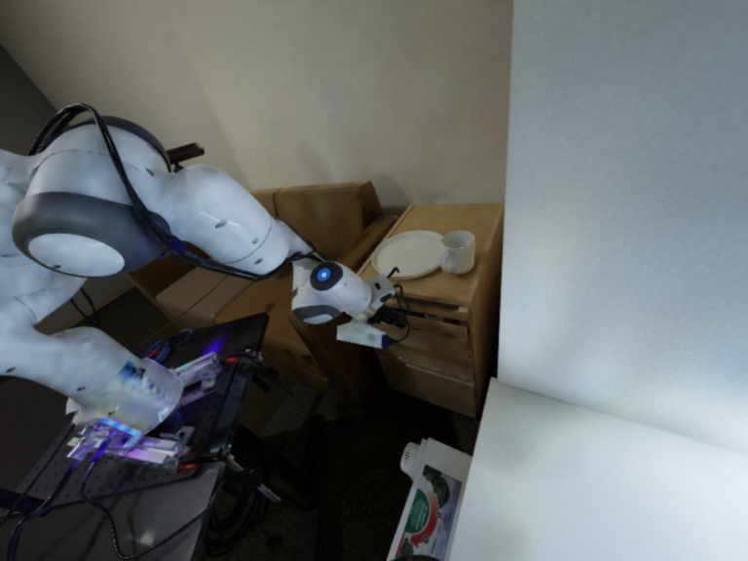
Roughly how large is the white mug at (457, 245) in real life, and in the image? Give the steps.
True span ≈ 12.5 cm
Edge pixels: (457, 231), (457, 273)
Span in the image = 273 − 231 = 42 px
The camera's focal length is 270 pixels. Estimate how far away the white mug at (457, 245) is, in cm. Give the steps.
Distance = focal length × true span / span in the image = 270 × 12.5 / 42 = 80.4 cm
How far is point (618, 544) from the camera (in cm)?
31.1
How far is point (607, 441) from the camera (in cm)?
38.4
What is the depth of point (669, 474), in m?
0.34
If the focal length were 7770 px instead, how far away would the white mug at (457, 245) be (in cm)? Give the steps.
Distance = focal length × true span / span in the image = 7770 × 12.5 / 42 = 2312.5 cm
